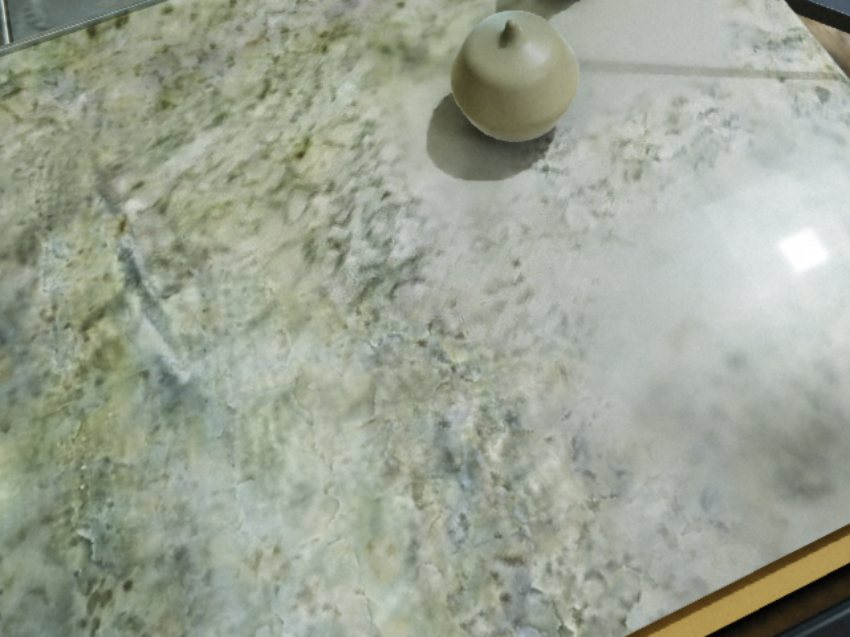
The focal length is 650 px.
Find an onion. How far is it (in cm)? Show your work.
Position in the image: (524, 96)
Edges: (470, 31), (559, 121)
Size in pixels = √((559 - 470)² + (121 - 31)²) = 127 px
Physical size ≈ 5.4 cm
Depth = focal length · physical size / size in pixels = 650 · 5.4 / 127 = 27.6 cm
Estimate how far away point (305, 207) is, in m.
0.300
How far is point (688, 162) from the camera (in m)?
0.300
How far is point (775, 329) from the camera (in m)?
0.266
